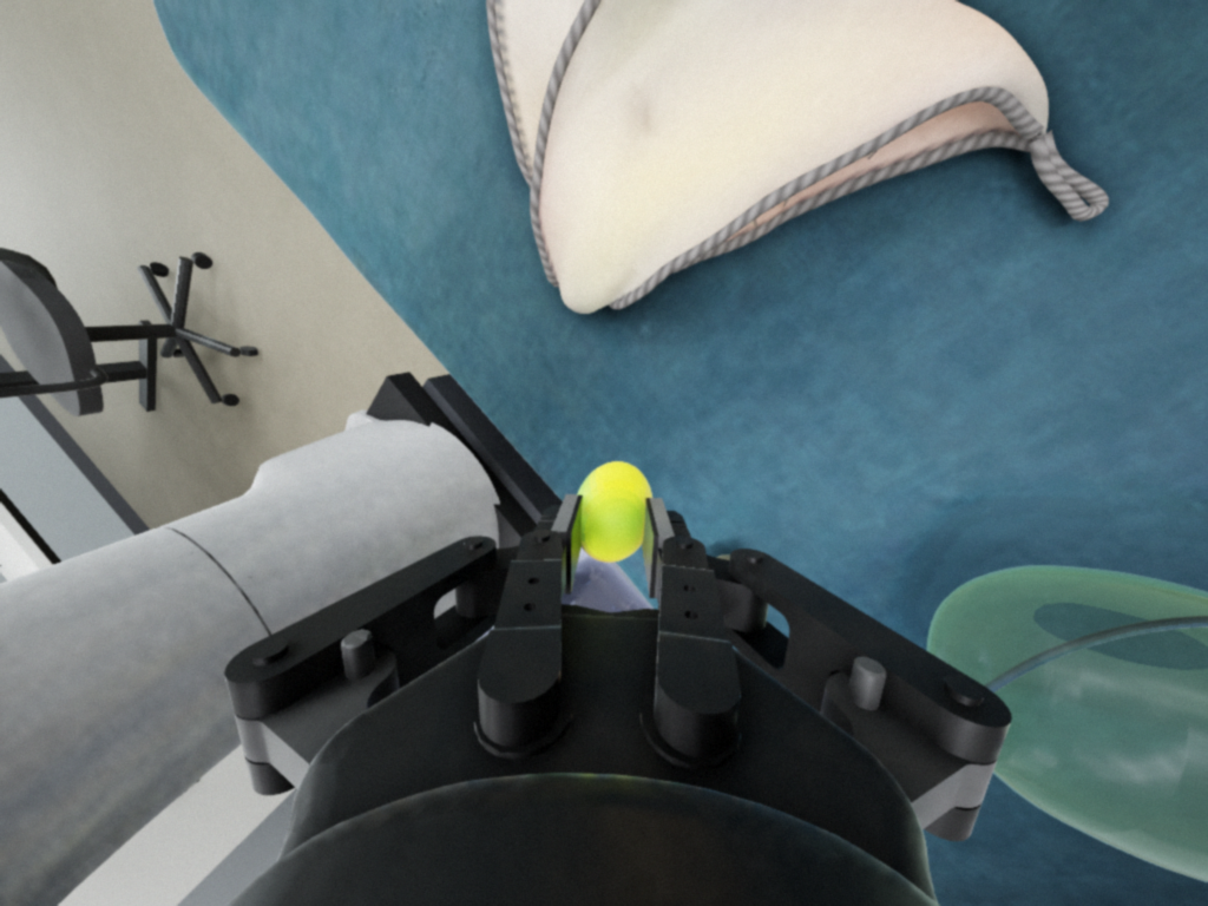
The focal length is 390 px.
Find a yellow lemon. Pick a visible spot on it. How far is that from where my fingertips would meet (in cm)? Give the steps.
Where the fingertips would meet: pixel (612, 527), depth: about 15.4 cm
Yellow lemon: pixel (622, 512), depth: about 14.8 cm
Forward = object depth - fingertip depth = 14.8 - 15.4 = -0.6 cm
Right of the fingertips: about 0.3 cm
Down from the fingertips: about -0.6 cm
Straight-line distance = sqrt(forward^2 + right^2 + down^2) = sqrt((-0.6)^2 + 0.3^2 + (-0.6)^2) = 0.9 cm
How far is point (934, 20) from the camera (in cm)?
12.5
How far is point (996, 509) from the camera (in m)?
0.177
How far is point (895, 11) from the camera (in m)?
0.126
